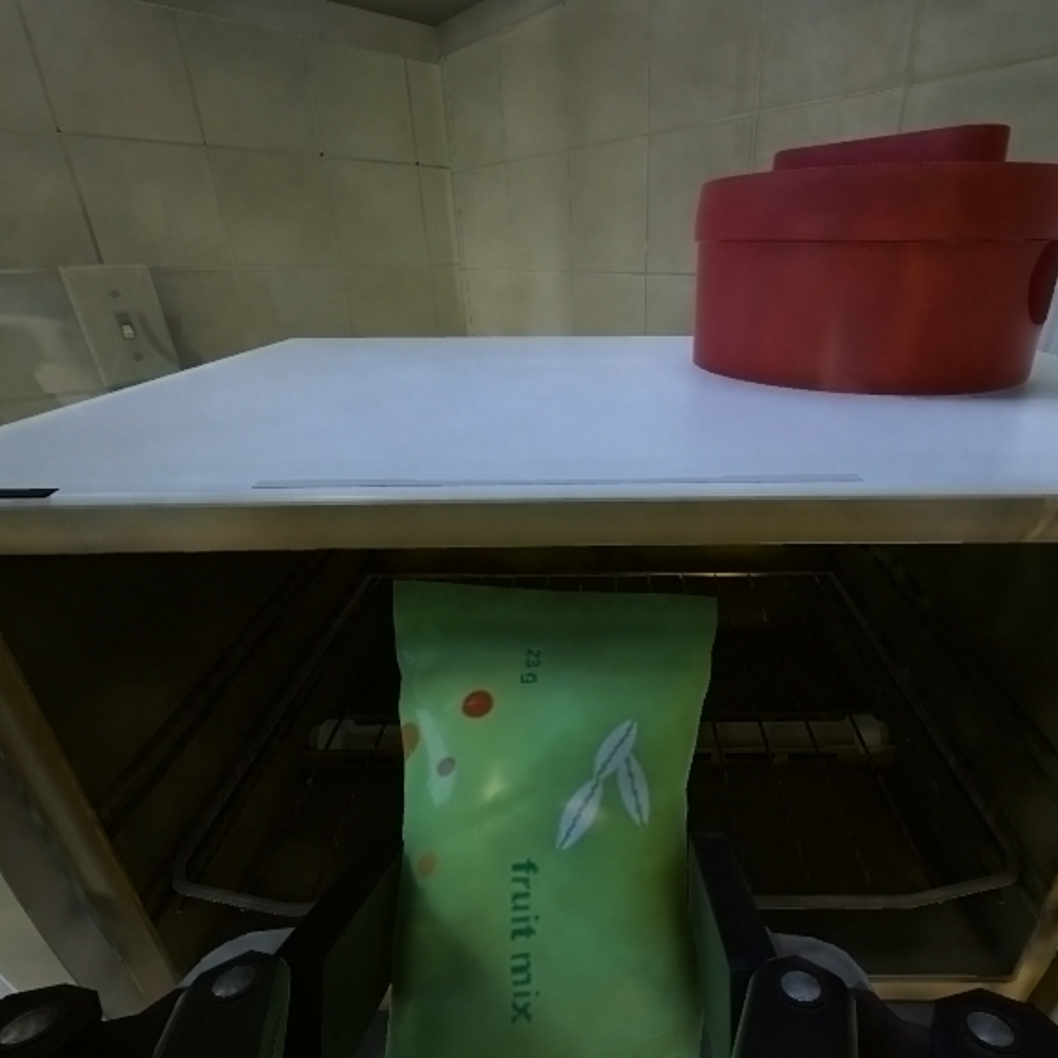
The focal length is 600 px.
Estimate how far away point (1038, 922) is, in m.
0.176
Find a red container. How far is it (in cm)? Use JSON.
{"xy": [777, 267], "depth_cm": 17.9}
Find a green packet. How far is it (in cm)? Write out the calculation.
Location: (528, 805)
Edges: (404, 819), (684, 823)
Size in pixels = √((684 - 404)² + (823 - 819)²) = 280 px
Physical size ≈ 5.2 cm
Depth = focal length · physical size / size in pixels = 600 · 5.2 / 280 = 11.1 cm
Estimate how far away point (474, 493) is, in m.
0.112
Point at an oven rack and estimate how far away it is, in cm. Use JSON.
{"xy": [193, 891], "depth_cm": 17.3}
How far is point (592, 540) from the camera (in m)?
0.120
